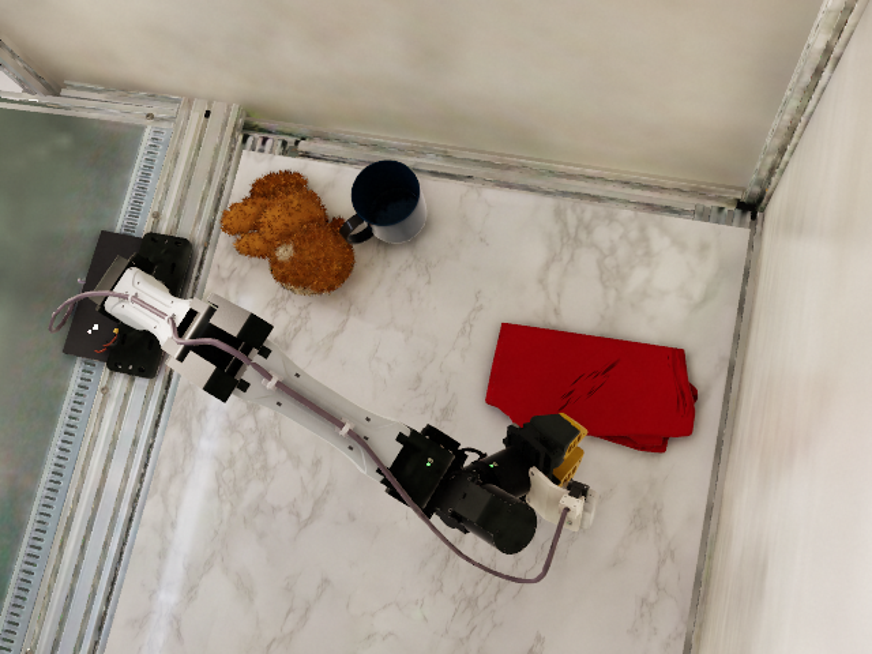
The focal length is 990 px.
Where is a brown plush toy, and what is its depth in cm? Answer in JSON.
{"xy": [308, 260], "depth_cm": 125.3}
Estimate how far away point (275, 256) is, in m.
1.27
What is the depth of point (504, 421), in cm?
125.5
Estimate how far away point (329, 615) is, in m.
1.23
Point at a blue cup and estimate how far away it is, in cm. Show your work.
Location: (376, 206)
Endpoints: (380, 160), (383, 240)
Size in the image = √((383 − 380)² + (240 − 160)²) = 80 px
Physical size ≈ 10.5 cm
Distance = focal length × physical size ÷ size in the image = 990 × 10.5 ÷ 80 = 129.9 cm
